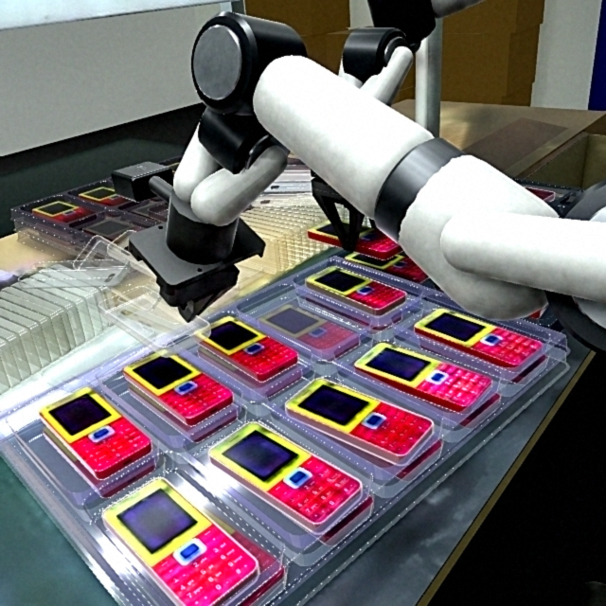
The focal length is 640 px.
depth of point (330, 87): 38.4cm
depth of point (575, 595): 103.9cm
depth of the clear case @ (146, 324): 61.3cm
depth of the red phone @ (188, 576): 40.9cm
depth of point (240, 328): 69.1cm
